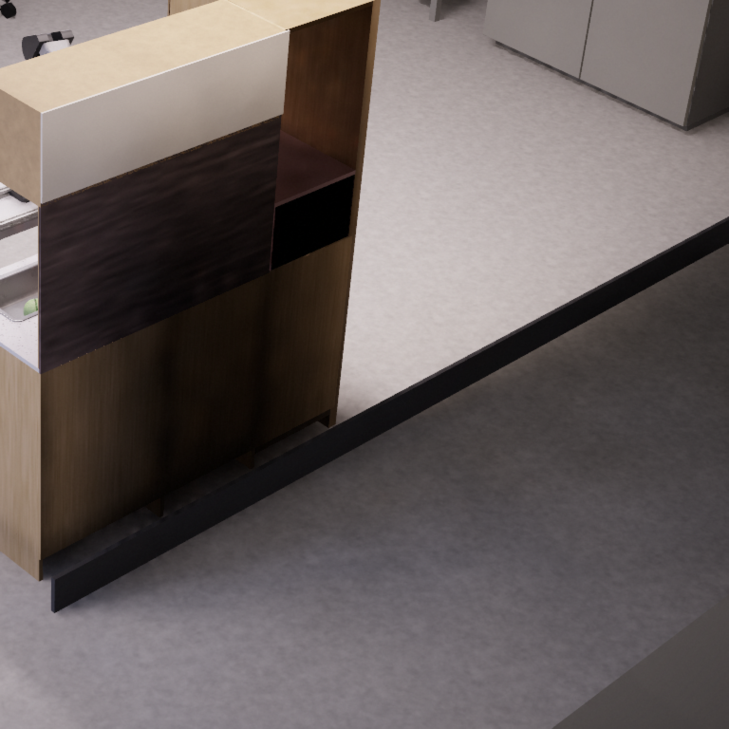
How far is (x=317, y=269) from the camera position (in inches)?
186.82

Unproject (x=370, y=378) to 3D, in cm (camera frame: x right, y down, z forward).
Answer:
(1.7, 3.8, 533.2)

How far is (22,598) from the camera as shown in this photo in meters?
4.439

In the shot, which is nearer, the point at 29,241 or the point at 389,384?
the point at 389,384

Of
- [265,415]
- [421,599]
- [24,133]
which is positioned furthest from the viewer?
[265,415]

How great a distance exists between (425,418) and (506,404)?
0.806ft

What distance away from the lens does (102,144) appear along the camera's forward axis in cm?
397.6

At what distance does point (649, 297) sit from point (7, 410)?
2.289 meters

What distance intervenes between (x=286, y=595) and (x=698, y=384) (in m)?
1.548

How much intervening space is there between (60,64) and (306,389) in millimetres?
1269

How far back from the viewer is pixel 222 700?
13.863 feet

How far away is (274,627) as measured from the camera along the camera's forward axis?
4.438 m

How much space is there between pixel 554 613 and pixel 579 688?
25.6cm

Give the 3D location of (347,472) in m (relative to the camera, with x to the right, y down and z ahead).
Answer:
(-0.043, 0.280, 4.962)

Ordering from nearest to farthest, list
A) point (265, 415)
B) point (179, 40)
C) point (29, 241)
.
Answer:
1. point (179, 40)
2. point (265, 415)
3. point (29, 241)

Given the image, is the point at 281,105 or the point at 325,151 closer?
the point at 281,105

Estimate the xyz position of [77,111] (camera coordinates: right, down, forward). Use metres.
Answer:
(-0.582, -0.513, 3.877)

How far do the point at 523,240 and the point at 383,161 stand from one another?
2.081ft

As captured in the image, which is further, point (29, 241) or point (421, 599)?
point (29, 241)

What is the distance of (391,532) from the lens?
15.661 feet

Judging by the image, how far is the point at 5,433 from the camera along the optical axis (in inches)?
171.57

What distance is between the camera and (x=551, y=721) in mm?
4267

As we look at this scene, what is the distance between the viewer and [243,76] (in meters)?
4.206
